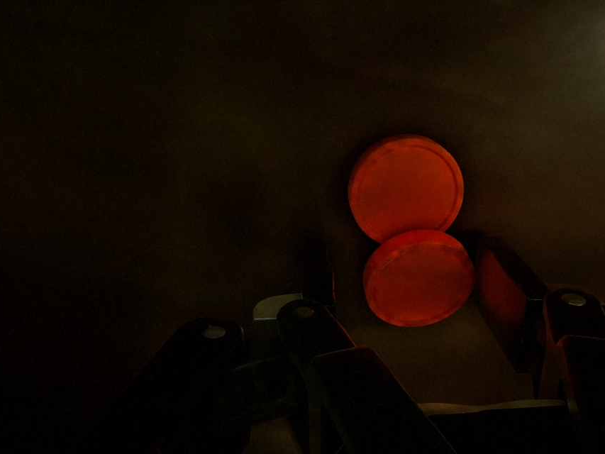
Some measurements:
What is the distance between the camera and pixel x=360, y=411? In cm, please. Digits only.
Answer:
8.6
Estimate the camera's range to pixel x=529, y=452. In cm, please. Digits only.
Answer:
8.7
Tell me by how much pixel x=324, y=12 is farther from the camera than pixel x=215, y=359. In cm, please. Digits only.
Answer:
3.9
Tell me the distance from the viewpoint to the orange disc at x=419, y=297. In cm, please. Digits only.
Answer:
16.7
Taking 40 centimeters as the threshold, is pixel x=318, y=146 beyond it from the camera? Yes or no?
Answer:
no
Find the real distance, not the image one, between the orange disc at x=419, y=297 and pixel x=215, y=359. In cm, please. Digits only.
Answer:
7.7
